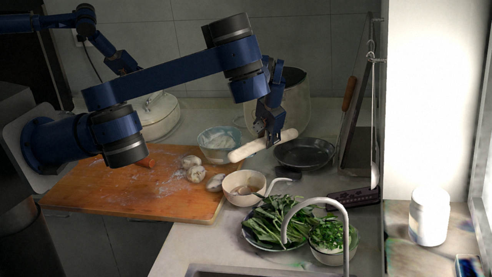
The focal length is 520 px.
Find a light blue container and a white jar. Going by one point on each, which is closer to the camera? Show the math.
Light blue container: pixel (219, 130), depth ≈ 183.8 cm
White jar: pixel (433, 199), depth ≈ 110.4 cm
Compare the depths: 110.4 < 183.8
Closer to the camera: white jar
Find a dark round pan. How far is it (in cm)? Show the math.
Pixel: (291, 152)
Opposite edges: (272, 154), (334, 154)
Size in pixels = 334 − 272 = 62 px
True size ≈ 20.5 cm
Depth = focal length × true size ÷ size in pixels = 520 × 20.5 ÷ 62 = 171.9 cm
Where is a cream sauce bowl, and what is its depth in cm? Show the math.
Pixel: (255, 180)
Opposite edges: (222, 188), (265, 188)
Size in pixels = 265 − 222 = 43 px
True size ≈ 13.1 cm
Depth = focal length × true size ÷ size in pixels = 520 × 13.1 ÷ 43 = 158.4 cm
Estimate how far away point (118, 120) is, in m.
1.008
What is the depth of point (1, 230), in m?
1.302
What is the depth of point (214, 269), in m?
1.370
